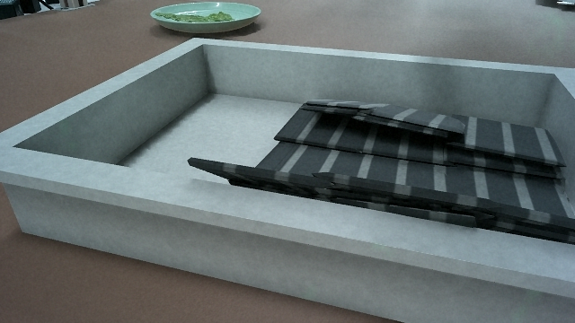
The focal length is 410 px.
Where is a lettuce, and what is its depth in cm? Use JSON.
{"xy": [219, 15], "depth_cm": 73.6}
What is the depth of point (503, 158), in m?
0.301
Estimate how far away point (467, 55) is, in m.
0.606
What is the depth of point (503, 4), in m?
0.985
